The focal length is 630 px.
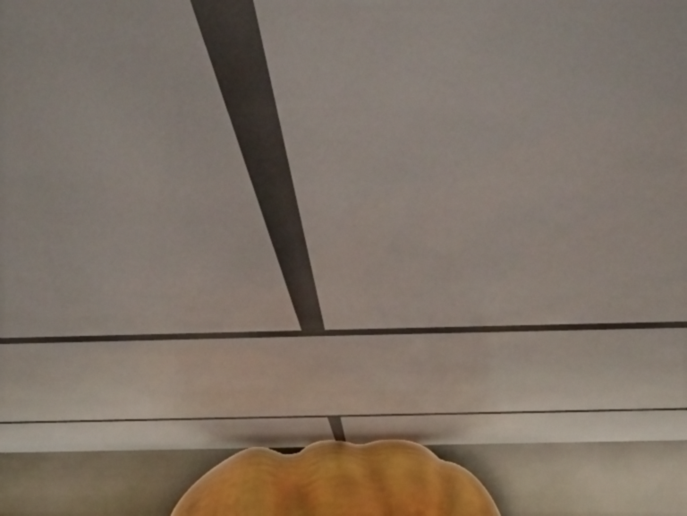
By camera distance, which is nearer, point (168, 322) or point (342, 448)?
point (168, 322)

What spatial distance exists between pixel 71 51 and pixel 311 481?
0.085 metres

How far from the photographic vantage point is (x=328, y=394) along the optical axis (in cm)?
6.9

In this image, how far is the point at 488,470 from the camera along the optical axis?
111mm

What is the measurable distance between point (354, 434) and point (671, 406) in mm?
45

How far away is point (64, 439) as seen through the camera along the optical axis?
0.100 meters

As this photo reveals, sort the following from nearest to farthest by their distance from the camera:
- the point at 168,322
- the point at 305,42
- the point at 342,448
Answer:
the point at 305,42 < the point at 168,322 < the point at 342,448

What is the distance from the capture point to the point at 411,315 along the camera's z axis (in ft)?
0.143

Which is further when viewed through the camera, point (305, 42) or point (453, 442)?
point (453, 442)

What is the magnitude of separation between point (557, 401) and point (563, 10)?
0.213 ft

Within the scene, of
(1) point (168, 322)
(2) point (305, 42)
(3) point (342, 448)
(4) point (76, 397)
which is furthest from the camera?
(3) point (342, 448)

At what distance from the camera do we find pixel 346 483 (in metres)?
0.094

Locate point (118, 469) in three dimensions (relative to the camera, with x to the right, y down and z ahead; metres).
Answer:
(-0.040, 0.038, 0.114)

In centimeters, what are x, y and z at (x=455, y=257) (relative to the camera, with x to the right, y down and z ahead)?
(0.6, 0.0, 3.4)

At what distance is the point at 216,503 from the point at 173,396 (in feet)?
0.101

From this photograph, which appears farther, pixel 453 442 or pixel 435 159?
pixel 453 442

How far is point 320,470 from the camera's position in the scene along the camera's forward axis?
0.096 m

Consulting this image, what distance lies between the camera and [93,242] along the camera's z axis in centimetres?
3.2

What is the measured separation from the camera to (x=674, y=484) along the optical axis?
4.30 inches

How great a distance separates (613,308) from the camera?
0.043 meters

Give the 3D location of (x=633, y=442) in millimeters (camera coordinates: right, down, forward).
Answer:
(52, 33, 112)
